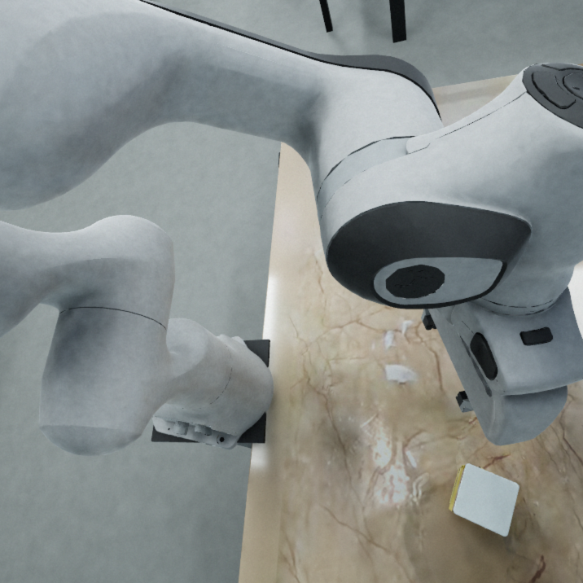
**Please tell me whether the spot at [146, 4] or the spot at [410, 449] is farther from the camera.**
The spot at [410, 449].

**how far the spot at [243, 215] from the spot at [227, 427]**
129.9 cm.

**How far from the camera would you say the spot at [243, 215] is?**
186.8 cm.

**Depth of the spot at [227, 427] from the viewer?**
68.7 cm.

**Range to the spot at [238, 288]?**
173.2 cm.

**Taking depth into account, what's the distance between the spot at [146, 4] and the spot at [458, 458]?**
64.2 cm.

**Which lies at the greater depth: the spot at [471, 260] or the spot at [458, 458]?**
The spot at [458, 458].

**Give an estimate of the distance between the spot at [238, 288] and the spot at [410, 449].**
116.1 cm.

